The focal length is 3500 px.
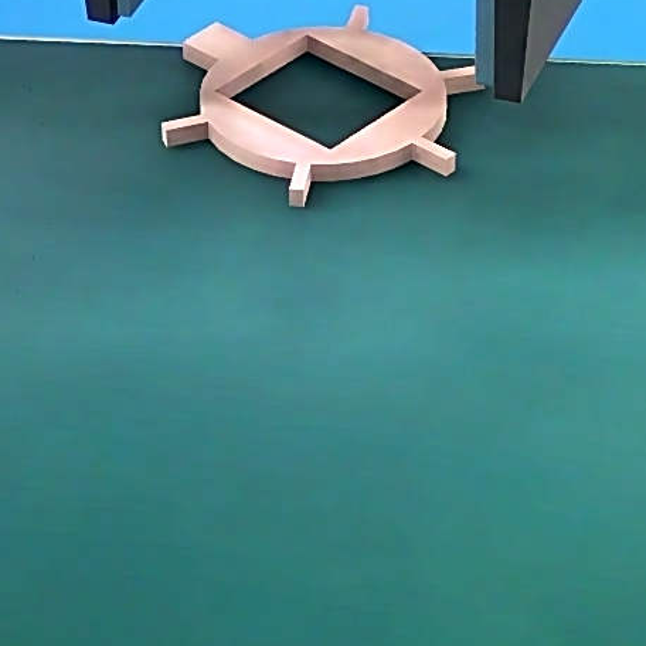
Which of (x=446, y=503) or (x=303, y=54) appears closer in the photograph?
(x=446, y=503)

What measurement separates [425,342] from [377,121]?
0.164ft

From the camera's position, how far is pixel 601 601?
0.445 metres

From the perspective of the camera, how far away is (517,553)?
0.452 meters

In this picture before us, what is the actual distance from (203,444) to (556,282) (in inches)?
2.39

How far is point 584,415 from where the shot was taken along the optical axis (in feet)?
1.557

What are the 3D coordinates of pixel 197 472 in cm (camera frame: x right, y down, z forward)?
(-1.7, 2.0, 46.6)

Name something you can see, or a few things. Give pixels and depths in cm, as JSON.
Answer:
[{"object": "pink ring", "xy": [230, 58], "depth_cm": 53.9}]

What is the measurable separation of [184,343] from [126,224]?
0.098 feet

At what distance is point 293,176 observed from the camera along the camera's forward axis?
0.514 m

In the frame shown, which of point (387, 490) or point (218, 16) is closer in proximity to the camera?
point (387, 490)

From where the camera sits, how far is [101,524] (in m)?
0.458

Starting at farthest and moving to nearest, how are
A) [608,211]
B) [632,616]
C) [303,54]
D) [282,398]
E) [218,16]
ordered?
[218,16]
[303,54]
[608,211]
[282,398]
[632,616]

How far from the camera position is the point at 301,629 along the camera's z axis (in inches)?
17.37

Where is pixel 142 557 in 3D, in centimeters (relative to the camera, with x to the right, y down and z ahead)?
(-2.3, 3.0, 45.2)

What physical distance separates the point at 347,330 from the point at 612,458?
0.148ft

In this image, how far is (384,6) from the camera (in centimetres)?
198.7

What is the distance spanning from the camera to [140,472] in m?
0.466
